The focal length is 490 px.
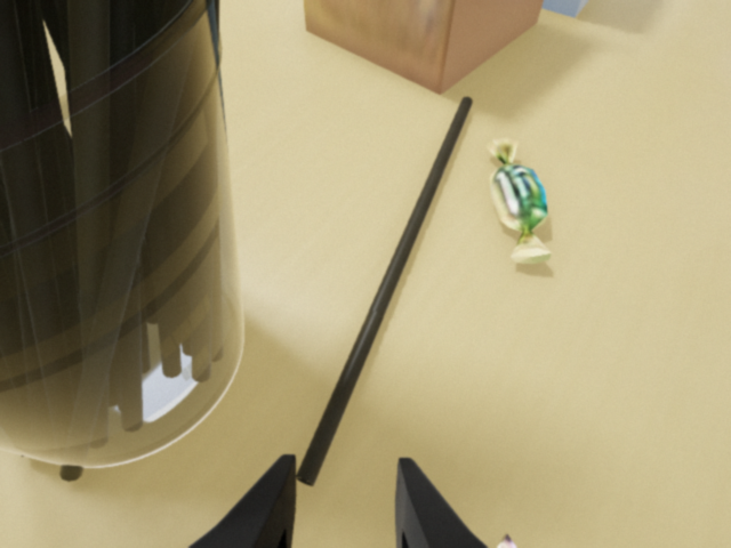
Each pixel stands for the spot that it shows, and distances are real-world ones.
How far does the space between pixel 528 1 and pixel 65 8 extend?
268mm

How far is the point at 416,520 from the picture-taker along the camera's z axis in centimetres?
7.9

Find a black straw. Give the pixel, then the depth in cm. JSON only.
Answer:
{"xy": [359, 357], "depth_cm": 15.9}

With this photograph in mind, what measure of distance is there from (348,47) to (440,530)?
0.268m

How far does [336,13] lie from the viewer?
271 millimetres

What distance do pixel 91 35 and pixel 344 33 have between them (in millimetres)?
222

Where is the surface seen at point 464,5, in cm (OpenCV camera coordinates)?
(4.6, -12.6, 22.8)

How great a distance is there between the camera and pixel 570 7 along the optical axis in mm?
312

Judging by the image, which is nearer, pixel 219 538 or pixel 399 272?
pixel 219 538

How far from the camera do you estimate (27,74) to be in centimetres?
8.9

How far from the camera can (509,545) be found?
0.126 meters

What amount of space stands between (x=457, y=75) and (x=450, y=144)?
60mm

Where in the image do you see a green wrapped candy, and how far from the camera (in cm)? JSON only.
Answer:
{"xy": [522, 206], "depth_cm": 19.5}

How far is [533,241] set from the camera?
0.186 meters

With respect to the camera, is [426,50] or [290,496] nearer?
[290,496]

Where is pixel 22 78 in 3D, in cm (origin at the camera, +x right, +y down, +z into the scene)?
(-5.8, -3.3, 8.2)

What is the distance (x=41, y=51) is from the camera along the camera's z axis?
3.90 inches

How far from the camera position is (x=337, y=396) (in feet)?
0.495

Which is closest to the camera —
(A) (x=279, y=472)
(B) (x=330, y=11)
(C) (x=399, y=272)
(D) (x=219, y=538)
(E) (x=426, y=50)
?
(D) (x=219, y=538)
